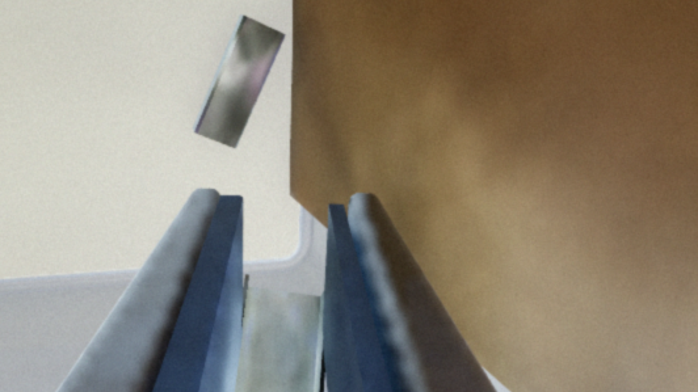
Determine the length of the metal strip at (248, 72).
a. 3.4 centimeters
b. 10.1 centimeters
c. 5.9 centimeters
d. 17.4 centimeters
a. 3.4 centimeters
Judging by the image, how wide do you think the metal strip at (248, 72) is (centimetres)?
1.3 centimeters
